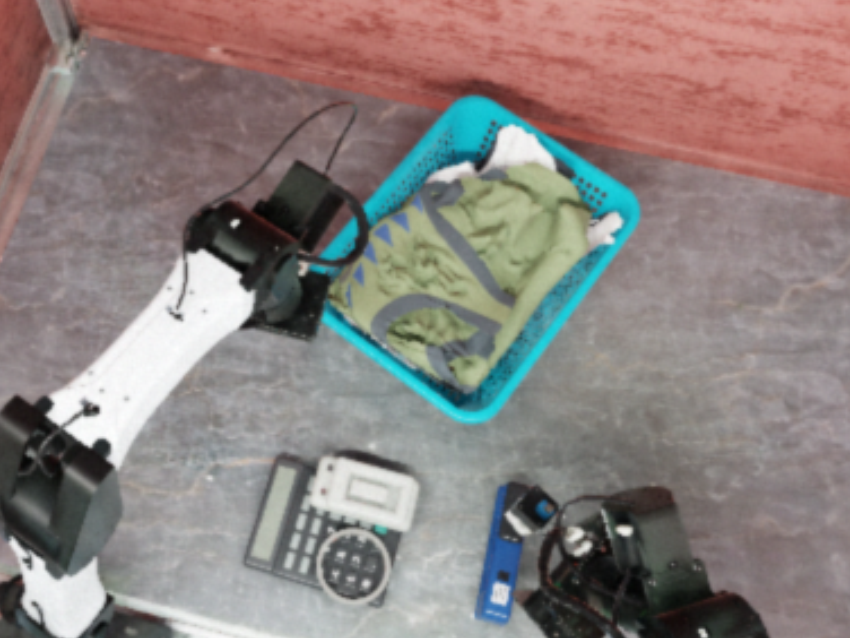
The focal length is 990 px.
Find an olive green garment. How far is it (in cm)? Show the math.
Position in the image: (437, 304)
Opposite edges: (402, 204), (535, 309)
Size in pixels = sqrt((535 - 402)^2 + (309 - 204)^2) = 169 px
Real size ≈ 19.9 cm
Distance = focal length * real size / size in pixels = 990 * 19.9 / 169 = 116.6 cm
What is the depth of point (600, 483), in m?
1.135
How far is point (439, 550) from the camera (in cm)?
110.6
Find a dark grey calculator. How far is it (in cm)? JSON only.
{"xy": [292, 519], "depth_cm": 110.6}
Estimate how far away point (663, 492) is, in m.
0.820
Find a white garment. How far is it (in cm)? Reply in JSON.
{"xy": [514, 152], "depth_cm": 118.6}
